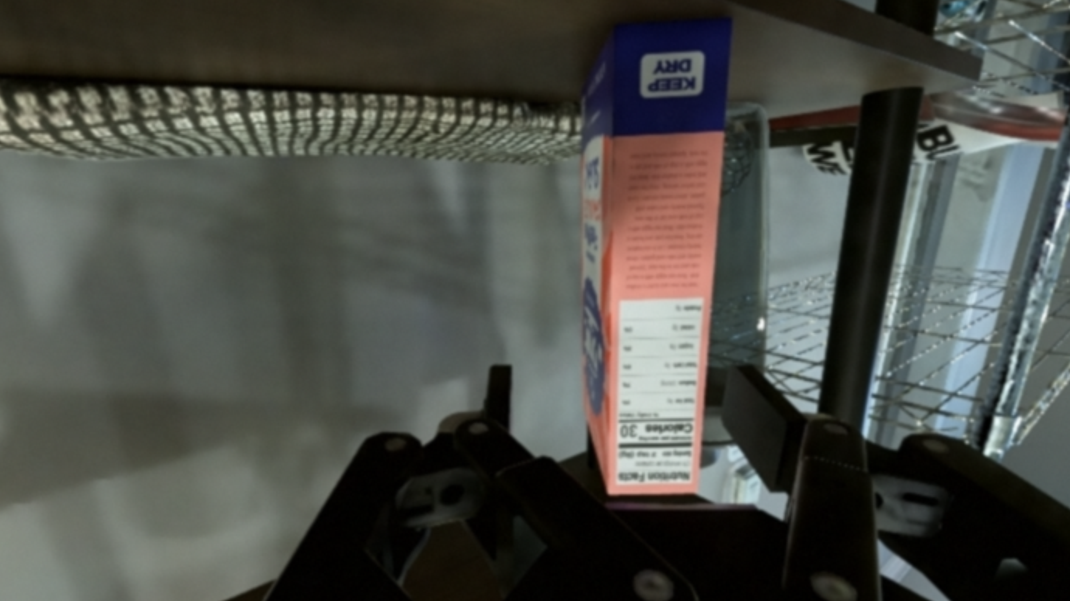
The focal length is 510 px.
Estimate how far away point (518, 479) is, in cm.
9.4
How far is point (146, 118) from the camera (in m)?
0.20
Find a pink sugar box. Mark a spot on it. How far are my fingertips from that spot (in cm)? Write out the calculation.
Where the fingertips would meet: pixel (616, 381), depth ≈ 17.0 cm
Pink sugar box: pixel (635, 141), depth ≈ 16.5 cm
Forward = object depth − fingertip depth = 16.5 − 17.0 = -0.5 cm
Right of the fingertips ≈ 0.6 cm
Down from the fingertips ≈ -7.8 cm
Straight-line distance = √(forward² + right² + down²) = √((-0.5)² + 0.6² + (-7.8)²) = 7.8 cm
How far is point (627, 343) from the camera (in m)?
0.18
